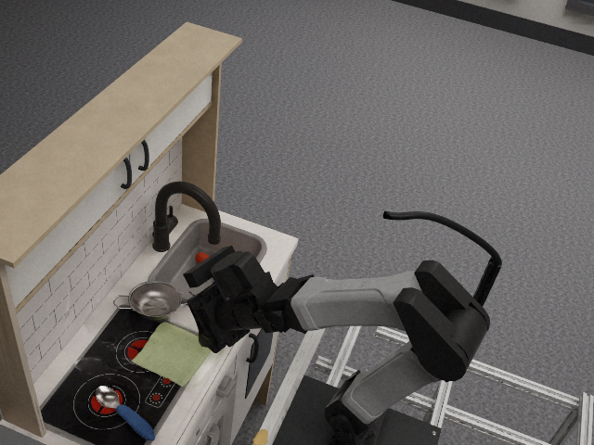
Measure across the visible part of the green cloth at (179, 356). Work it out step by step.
Real size: about 10.8 cm
Opposite edges: (148, 341), (200, 366)
Size in the image = sqrt((200 - 148)^2 + (366 - 341)^2) = 58 px
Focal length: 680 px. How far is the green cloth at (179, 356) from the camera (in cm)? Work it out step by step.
Distance = focal length * real size / size in the image = 680 * 10.8 / 58 = 126.6 cm
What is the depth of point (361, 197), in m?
2.647
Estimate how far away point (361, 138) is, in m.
2.947
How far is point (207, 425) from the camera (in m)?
1.266
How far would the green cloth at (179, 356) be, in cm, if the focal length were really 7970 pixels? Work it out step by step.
Distance = focal length * real size / size in the image = 7970 * 10.8 / 58 = 1484.1 cm
